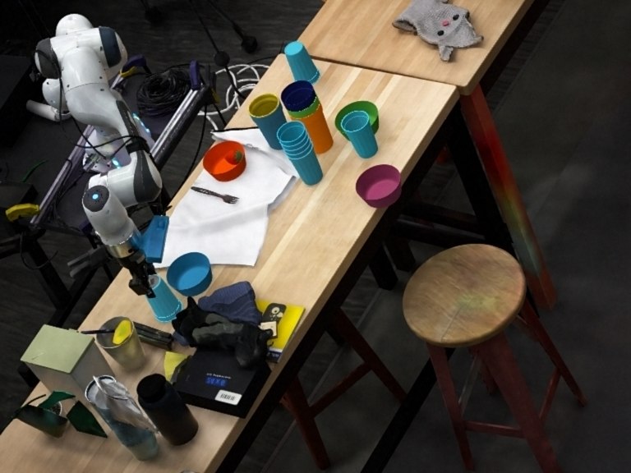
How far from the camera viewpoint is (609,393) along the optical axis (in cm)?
495.0

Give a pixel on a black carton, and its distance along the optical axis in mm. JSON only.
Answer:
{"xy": [234, 393], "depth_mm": 3992}

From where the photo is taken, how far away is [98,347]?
4.15 meters

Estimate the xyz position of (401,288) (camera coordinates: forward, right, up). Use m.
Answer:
(5.474, 0.275, -0.167)

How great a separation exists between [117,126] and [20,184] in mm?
834

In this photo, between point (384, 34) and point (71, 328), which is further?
point (71, 328)

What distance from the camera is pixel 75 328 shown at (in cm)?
586.5

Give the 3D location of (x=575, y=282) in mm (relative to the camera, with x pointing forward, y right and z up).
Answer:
(5253, 800, -140)

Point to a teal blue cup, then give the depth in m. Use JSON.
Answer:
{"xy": [361, 130], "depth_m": 4.353}

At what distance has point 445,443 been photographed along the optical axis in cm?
503.3

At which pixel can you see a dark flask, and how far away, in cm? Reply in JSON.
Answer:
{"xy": [154, 385], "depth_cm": 390.1}

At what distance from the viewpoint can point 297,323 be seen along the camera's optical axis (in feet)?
13.58

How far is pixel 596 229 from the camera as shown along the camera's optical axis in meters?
5.36

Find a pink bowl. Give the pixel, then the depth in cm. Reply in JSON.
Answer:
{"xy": [385, 181], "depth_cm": 435.7}

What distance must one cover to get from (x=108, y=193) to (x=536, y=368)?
1.66m

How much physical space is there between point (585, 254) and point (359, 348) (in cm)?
82.6

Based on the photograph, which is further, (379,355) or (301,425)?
(379,355)

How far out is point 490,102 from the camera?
5.88 m

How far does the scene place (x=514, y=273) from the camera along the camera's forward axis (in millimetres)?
4462

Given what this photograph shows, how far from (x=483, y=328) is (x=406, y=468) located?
804mm
